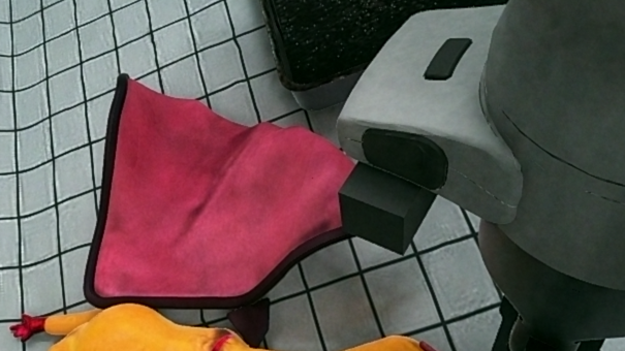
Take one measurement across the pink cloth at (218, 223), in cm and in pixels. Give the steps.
Actual size ≈ 14.1 cm
Edges: (197, 309), (244, 126)
Size in the image = √((244 - 197)² + (309 - 126)²) = 189 px
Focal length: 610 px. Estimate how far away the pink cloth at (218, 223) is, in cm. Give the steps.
Depth = focal length × actual size / size in the image = 610 × 14.1 / 189 = 45.5 cm
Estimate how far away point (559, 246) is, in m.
0.17
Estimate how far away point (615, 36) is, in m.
0.12
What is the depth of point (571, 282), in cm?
19.1
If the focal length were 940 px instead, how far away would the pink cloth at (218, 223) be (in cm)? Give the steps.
Depth = focal length × actual size / size in the image = 940 × 14.1 / 189 = 70.1 cm
